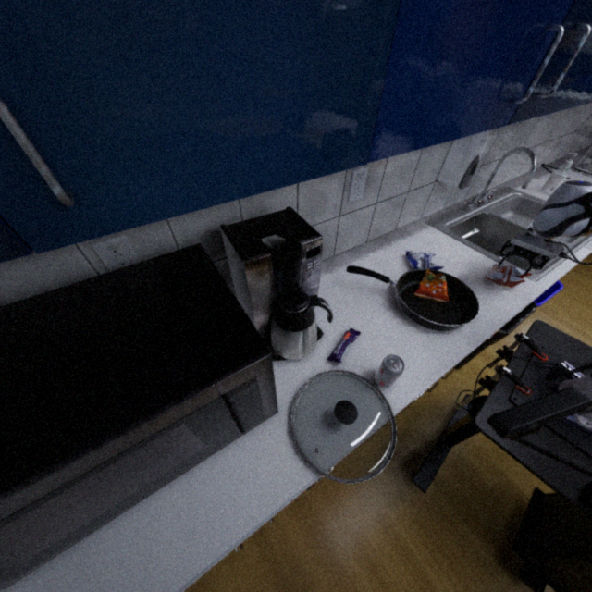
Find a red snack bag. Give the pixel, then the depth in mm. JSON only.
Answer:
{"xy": [508, 278], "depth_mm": 995}

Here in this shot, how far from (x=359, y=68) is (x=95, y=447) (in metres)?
0.596

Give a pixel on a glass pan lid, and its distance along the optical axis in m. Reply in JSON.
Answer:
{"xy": [328, 429], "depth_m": 0.628}

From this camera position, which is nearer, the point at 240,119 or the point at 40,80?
the point at 40,80

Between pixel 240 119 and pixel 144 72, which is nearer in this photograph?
pixel 144 72

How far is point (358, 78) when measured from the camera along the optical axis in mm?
311

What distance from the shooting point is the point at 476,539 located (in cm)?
114.3

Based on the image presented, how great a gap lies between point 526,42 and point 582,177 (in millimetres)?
2153

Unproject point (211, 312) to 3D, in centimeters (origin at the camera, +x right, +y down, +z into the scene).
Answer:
(-16.9, 3.2, 50.4)

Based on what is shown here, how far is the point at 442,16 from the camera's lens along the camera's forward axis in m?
0.321

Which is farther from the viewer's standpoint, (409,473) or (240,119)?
(409,473)

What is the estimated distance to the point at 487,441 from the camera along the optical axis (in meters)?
1.413

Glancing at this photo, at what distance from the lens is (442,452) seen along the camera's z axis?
129.9 cm

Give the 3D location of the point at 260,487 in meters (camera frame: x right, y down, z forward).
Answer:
(-0.082, 0.439, 0.578)

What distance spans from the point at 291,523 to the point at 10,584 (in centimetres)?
103.2

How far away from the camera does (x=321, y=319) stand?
0.906 metres

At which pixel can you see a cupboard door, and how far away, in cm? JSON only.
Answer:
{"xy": [445, 100], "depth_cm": 41.5}

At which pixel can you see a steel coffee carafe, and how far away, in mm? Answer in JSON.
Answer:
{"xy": [288, 339], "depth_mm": 714}

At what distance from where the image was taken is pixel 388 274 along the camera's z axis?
42.27 inches

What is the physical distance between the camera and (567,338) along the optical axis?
0.963 metres

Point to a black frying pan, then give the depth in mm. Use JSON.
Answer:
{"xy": [443, 314], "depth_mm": 921}

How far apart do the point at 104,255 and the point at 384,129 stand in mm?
662
